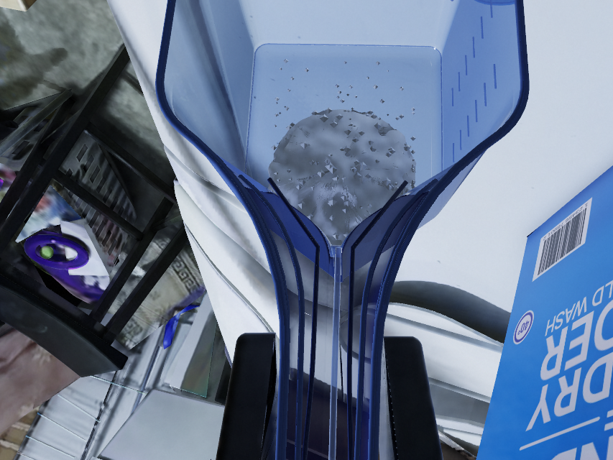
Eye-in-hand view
please estimate depth for the spot at (70, 129)
roughly 164.9 cm
I'd like the distance from the camera to the spot at (84, 359).
roughly 169.9 cm
Which lies at a shorter distance from the camera: the spot at (56, 147) or the spot at (532, 302)?
the spot at (532, 302)
Give an estimate of the distance between the spot at (373, 203) and the spot at (200, 261).
roughly 50.9 cm
camera to the spot at (373, 203) distance pls
roughly 17.6 cm
What distance separates the spot at (532, 302) from the spot at (70, 129)?
roughly 151.9 cm
The spot at (563, 162) — depth?
roughly 31.4 cm
How far does the camera sit from the spot at (200, 261)?
roughly 66.9 cm
